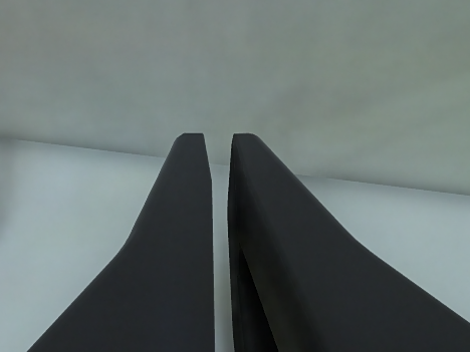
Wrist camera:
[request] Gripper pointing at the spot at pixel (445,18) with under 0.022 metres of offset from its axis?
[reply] No.
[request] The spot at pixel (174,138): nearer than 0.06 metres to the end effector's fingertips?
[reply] Yes.
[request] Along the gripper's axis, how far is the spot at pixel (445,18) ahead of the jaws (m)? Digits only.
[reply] 0.015
